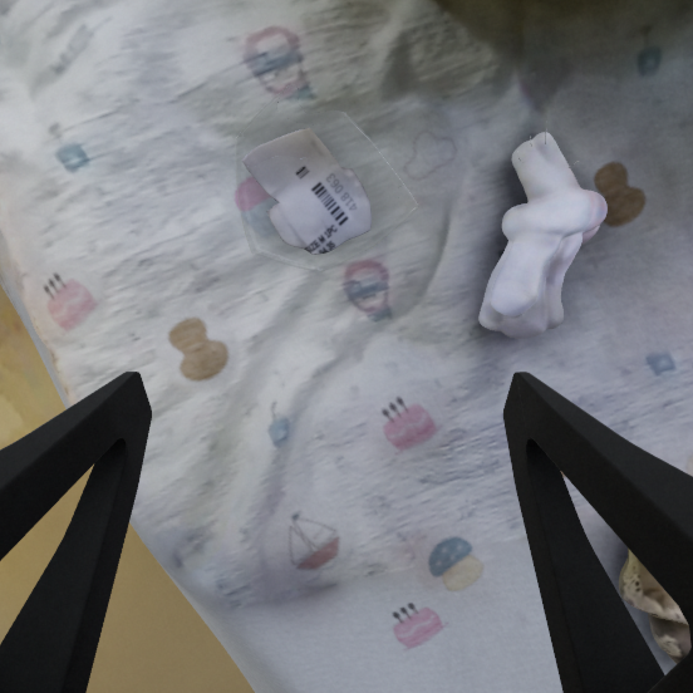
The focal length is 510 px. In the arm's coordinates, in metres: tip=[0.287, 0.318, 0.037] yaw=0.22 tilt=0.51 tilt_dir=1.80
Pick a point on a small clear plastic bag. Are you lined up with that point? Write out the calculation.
Small clear plastic bag: pixel (322, 222)
Going straight down, the gripper lands at: (333, 326)
Gap right in the picture ≈ -0.004 m
Gap up in the picture ≈ 0.044 m
Picture right, in the arm's axes = (cos(yaw), sin(yaw)) = (cos(0.22), sin(0.22)) = (0.976, 0.218)
Picture up, in the arm's axes = (-sin(yaw), cos(yaw)) = (-0.218, 0.976)
Move = gap right * picture right + gap up * picture up = -0.004 * (0.976, 0.218) + 0.044 * (-0.218, 0.976) = (-0.013, 0.042) m
Goal = tip + move = (0.287, 0.318) + (-0.013, 0.042) = (0.274, 0.360) m
Distance to move = sqrt((-0.013)^2 + 0.042^2) = 0.044 m
Lined up (within 0.02 m)? 0.044 >= 0.02, so no
